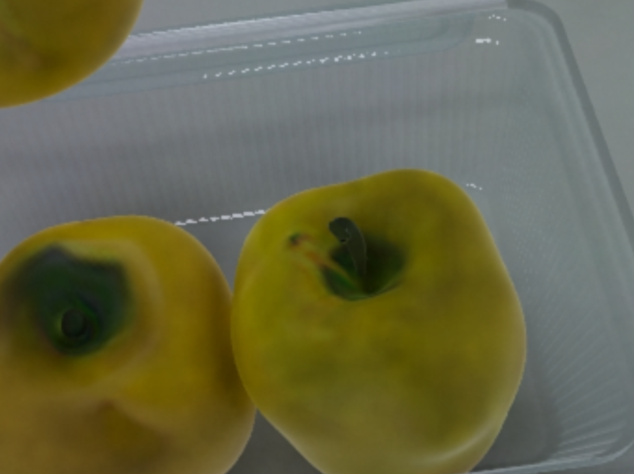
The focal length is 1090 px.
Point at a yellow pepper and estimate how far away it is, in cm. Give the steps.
Position in the image: (344, 298)
Opposite edges: (236, 367), (518, 300)
Span in pixels = sqrt((518 - 236)^2 + (367 - 300)^2) = 290 px
Physical span: about 7.1 cm
Depth = focal length * physical span / span in pixels = 1090 * 7.1 / 290 = 26.7 cm
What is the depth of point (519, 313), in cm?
27.3
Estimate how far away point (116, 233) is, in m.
0.282
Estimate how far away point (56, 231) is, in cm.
28.4
